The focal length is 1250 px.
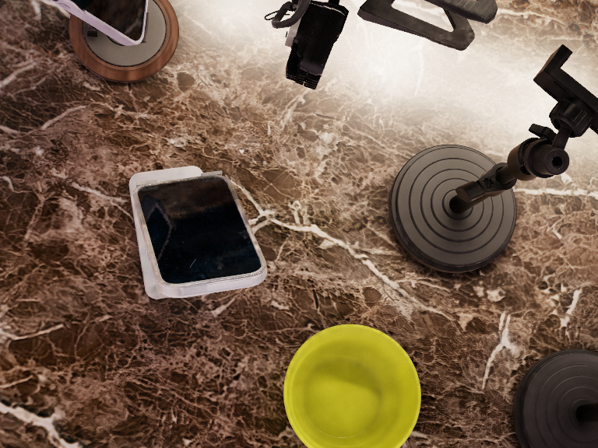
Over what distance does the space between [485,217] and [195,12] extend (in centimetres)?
31.4

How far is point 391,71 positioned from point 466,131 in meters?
0.087

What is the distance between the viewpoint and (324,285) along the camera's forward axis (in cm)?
107.6

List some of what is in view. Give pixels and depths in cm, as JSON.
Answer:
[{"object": "black phone stand", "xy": [435, 199], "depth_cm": 108.7}, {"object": "yellow green bowl", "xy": [352, 396], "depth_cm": 105.6}]

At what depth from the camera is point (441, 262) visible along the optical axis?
1.080 metres

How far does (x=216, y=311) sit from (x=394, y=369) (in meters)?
0.157

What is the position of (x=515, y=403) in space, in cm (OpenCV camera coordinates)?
(18.6, 15.5, 107.6)

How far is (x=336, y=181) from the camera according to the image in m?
1.098

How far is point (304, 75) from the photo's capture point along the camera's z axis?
81.4 cm

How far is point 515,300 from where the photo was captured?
3.617ft

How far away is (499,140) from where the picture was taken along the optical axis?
1.131m

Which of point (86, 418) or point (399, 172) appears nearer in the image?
point (86, 418)

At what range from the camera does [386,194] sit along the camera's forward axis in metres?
1.103

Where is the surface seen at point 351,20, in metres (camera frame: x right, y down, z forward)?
(0.048, -0.185, 1.132)

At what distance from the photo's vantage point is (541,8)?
3.826ft

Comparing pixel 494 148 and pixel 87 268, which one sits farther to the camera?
pixel 494 148

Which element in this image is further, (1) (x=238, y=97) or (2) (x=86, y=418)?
(1) (x=238, y=97)

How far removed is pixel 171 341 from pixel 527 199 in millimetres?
344
